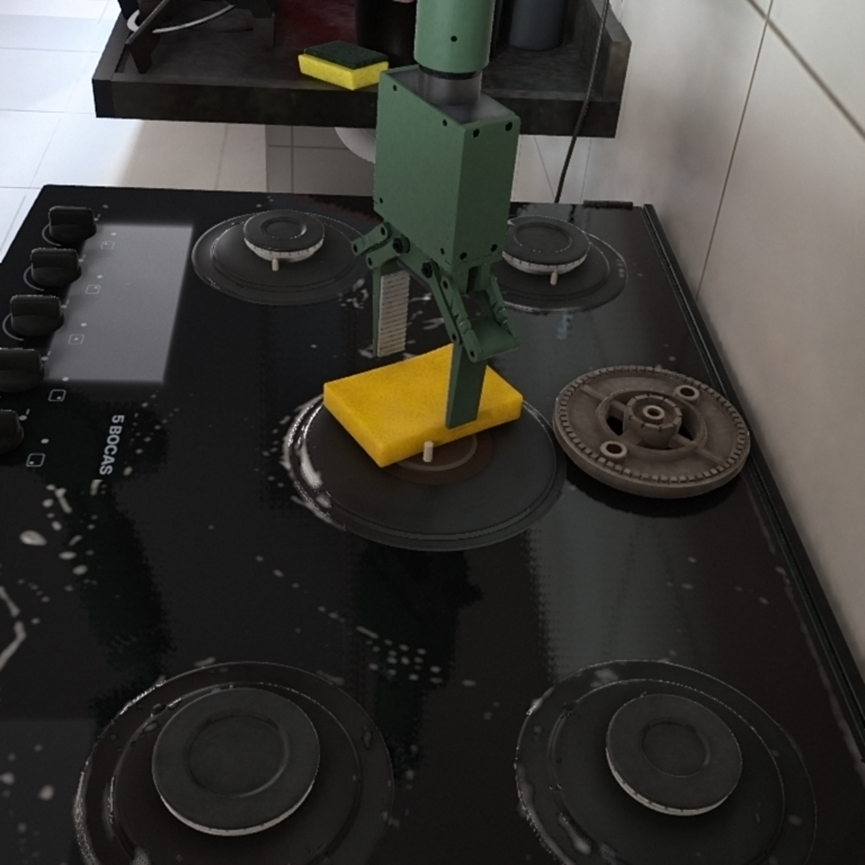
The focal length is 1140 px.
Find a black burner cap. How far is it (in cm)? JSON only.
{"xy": [213, 741], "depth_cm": 57.6}
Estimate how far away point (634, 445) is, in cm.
80.1
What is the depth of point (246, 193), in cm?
108.9
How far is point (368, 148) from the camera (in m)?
2.057
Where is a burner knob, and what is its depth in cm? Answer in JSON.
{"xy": [73, 226], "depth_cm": 99.7}
